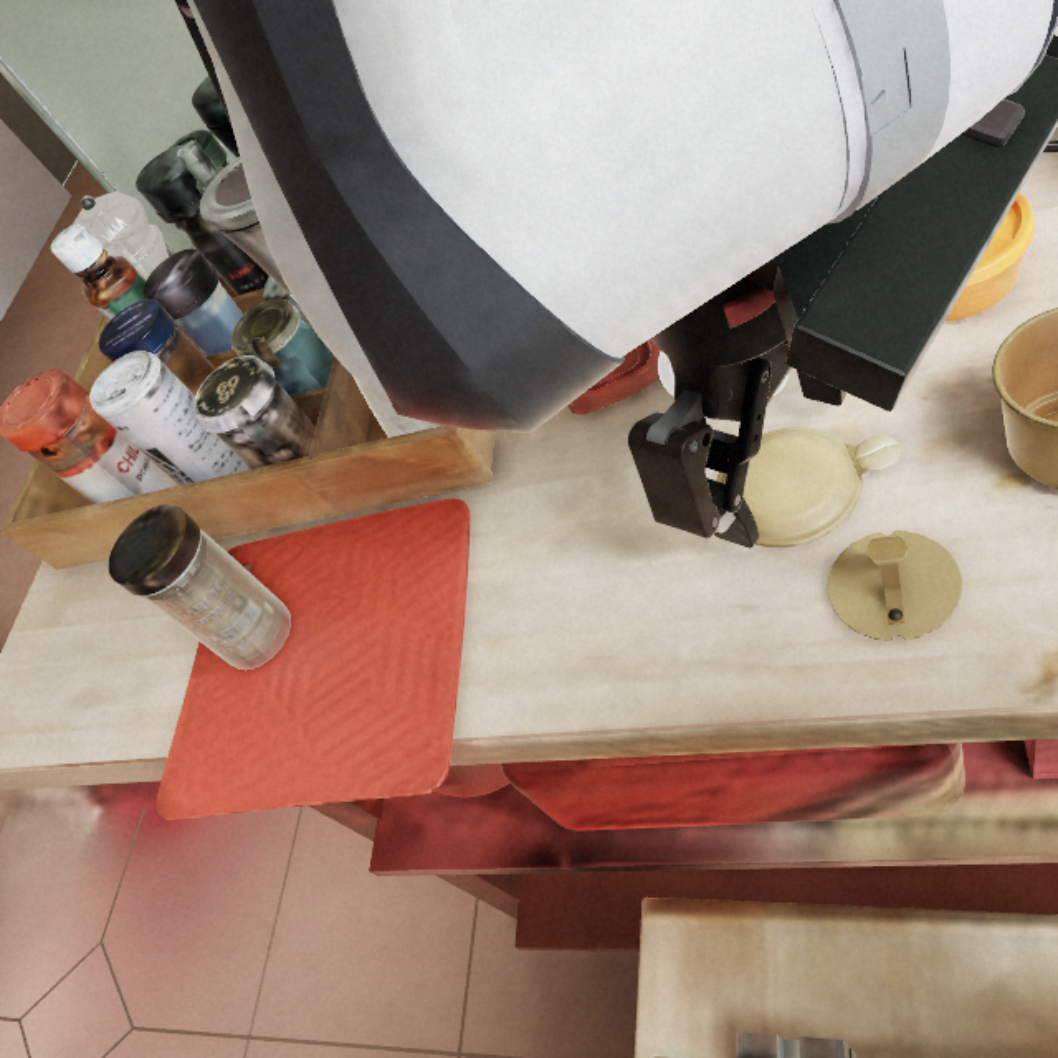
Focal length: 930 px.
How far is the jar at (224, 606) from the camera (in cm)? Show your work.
Actual size: about 4.7 cm
Opposite edges: (196, 639), (252, 575)
Size in the image = sqrt((252 - 196)^2 + (639 - 575)^2) = 85 px
Distance from the camera = focal length * actual size / size in the image = 930 * 4.7 / 85 = 51.4 cm
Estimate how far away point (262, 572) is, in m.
0.600
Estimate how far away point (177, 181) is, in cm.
65.6
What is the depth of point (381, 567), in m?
0.561
